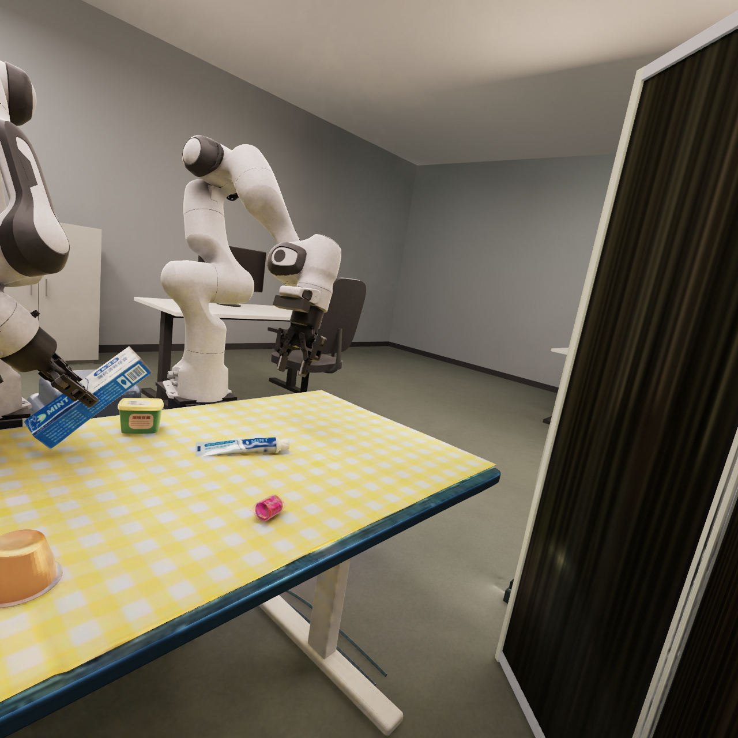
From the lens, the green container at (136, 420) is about 98.3 cm away.
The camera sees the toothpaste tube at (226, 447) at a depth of 96.1 cm.
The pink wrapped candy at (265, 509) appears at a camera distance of 72.7 cm.
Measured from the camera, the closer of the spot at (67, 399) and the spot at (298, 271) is the spot at (67, 399).
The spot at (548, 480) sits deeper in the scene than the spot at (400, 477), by 31.4 cm.
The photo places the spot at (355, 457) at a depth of 105.0 cm.
